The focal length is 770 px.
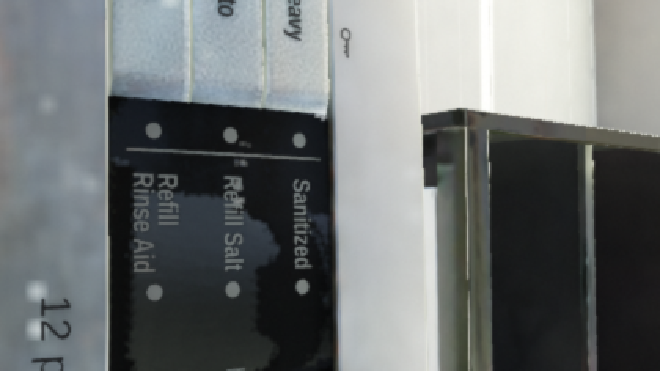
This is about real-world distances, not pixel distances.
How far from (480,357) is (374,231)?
907mm

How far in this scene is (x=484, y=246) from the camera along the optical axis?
104.1 centimetres

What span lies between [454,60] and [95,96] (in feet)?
4.841

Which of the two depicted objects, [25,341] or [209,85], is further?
[209,85]

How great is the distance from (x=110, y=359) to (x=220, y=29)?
0.203ft

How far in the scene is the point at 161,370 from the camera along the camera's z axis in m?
0.131

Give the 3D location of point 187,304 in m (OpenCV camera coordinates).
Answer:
(-0.025, 0.021, 0.135)

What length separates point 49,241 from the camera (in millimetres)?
122

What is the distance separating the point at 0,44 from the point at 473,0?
1.569 meters

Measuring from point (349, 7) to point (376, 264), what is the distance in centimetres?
5.3

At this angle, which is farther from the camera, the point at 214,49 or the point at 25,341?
the point at 214,49

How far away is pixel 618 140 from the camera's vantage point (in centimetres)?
129.1

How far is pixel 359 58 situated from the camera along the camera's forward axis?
15.9 cm

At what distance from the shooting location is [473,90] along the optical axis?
5.230 feet

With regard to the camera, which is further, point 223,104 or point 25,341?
point 223,104

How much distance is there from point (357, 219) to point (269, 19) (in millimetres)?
43

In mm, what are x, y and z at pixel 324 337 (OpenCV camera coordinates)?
(-1, 29, 150)

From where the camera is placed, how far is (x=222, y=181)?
0.460ft

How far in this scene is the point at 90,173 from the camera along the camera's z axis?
126 millimetres

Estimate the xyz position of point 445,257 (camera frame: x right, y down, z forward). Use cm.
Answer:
(15.2, 9.5, 103.9)

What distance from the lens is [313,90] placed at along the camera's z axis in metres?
0.152
